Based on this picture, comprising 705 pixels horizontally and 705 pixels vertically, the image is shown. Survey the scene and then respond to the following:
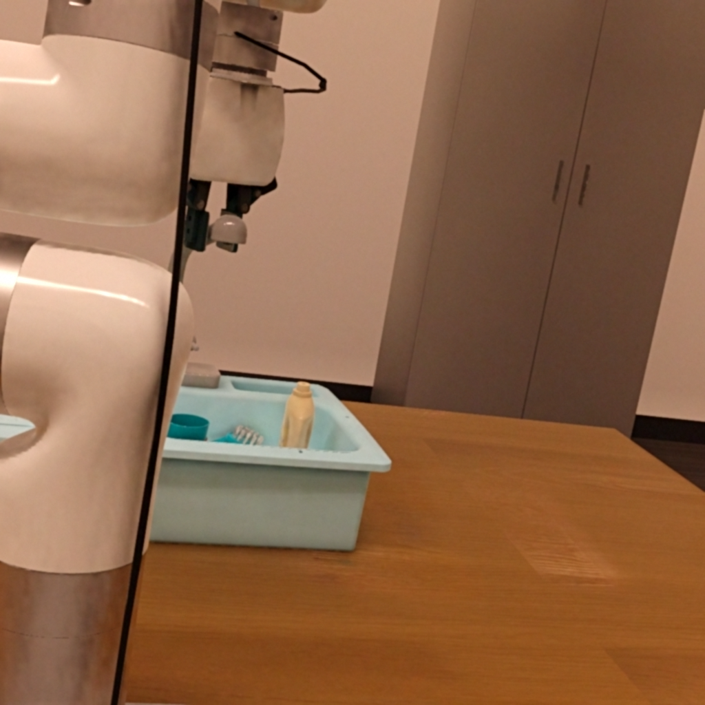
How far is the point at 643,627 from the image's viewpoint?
3.419 feet

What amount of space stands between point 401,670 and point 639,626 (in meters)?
0.275

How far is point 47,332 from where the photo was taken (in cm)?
56.7

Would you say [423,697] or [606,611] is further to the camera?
[606,611]

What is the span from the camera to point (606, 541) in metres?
1.253

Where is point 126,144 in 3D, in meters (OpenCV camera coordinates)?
(-0.113, -0.104, 0.571)

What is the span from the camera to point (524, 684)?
0.896m

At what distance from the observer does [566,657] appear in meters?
0.955

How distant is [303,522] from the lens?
107.9cm

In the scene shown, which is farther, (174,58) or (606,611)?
(606,611)

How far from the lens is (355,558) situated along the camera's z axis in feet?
3.572

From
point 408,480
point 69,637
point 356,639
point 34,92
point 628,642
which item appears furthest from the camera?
point 408,480

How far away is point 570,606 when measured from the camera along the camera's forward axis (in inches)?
41.76

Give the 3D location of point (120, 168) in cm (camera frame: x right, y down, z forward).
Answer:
(-11.7, -9.3, 57.3)

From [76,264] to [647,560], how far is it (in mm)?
826

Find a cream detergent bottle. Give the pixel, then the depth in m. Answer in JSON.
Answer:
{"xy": [300, 398], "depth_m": 1.141}

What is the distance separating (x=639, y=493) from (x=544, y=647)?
1.739ft

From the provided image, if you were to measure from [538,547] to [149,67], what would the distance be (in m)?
0.779
